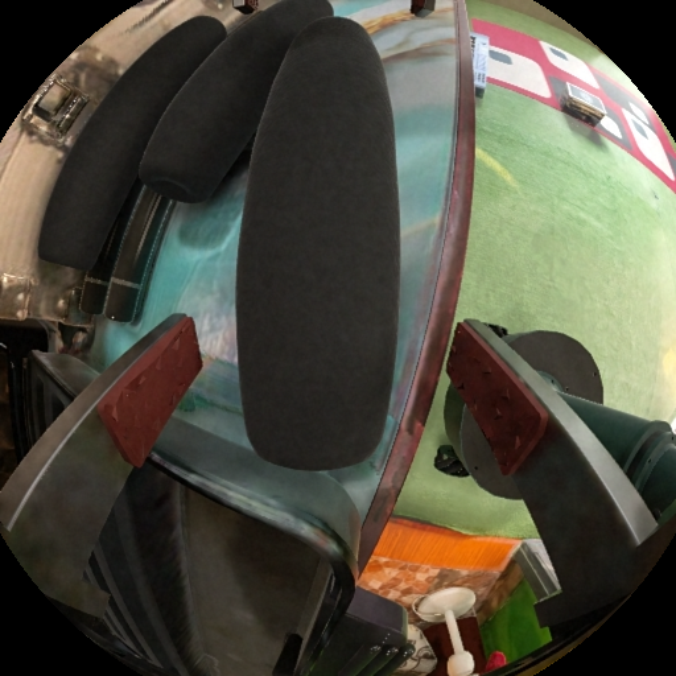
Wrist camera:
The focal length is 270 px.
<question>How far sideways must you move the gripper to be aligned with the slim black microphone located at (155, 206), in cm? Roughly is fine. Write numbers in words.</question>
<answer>left ten centimetres</answer>
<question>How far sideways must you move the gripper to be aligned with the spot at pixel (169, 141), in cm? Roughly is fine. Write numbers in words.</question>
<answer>left seven centimetres</answer>
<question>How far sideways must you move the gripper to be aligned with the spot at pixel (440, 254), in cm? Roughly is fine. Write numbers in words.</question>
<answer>right five centimetres</answer>
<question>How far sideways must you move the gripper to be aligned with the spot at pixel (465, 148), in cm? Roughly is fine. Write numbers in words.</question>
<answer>right seven centimetres</answer>
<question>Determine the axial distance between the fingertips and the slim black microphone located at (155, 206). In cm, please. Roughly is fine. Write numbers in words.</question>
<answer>eight centimetres</answer>
